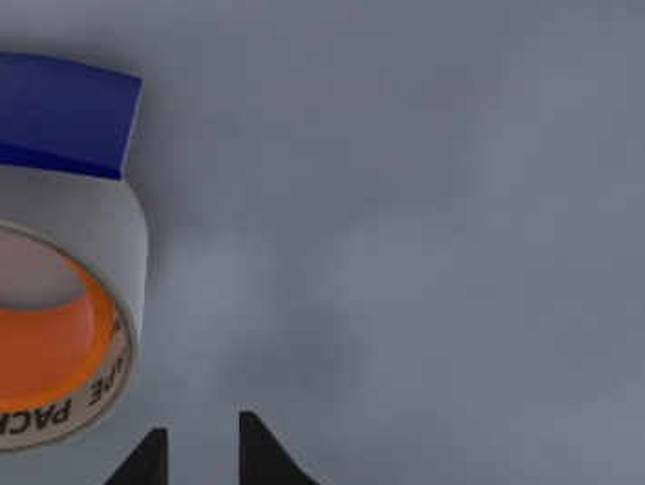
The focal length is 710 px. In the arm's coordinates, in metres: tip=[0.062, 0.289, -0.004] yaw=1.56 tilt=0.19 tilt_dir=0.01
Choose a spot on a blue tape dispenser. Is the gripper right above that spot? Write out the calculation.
Blue tape dispenser: pixel (39, 118)
Going straight down, the gripper lands at: (207, 208)
Gap right in the image ≈ -0.038 m
Gap up in the image ≈ 0.048 m
Image right, in the arm's axes = (cos(yaw), sin(yaw)) = (cos(1.56), sin(1.56)) = (0.011, 1.000)
Image up, in the arm's axes = (-sin(yaw), cos(yaw)) = (-1.000, 0.011)
Move = gap right × image right + gap up × image up = -0.038 × (0.011, 1.000) + 0.048 × (-1.000, 0.011) = (-0.048, -0.037) m
Target = tip + move = (0.062, 0.289) + (-0.048, -0.037) = (0.014, 0.252) m
Length of the move = √((-0.048)² + (-0.037)²) = 0.061 m
Lined up (within 0.02 m)? 0.061 ≥ 0.02, so no
